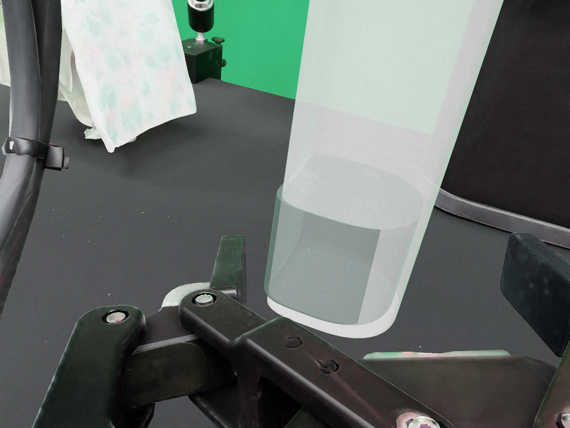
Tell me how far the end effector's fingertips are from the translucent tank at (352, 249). approximately 7.1cm
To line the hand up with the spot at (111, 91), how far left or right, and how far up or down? left by 15.2cm, up by 2.5cm
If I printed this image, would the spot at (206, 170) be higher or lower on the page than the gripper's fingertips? higher
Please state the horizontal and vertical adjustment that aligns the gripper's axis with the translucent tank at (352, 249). right by 0.6cm, down by 3.2cm
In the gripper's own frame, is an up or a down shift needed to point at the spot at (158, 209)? down
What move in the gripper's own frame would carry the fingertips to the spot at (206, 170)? left by 8.9cm, down by 4.5cm, forward by 25.5cm
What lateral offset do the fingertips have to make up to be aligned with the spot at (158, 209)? left by 11.6cm
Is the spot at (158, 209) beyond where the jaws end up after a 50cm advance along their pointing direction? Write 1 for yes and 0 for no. 0
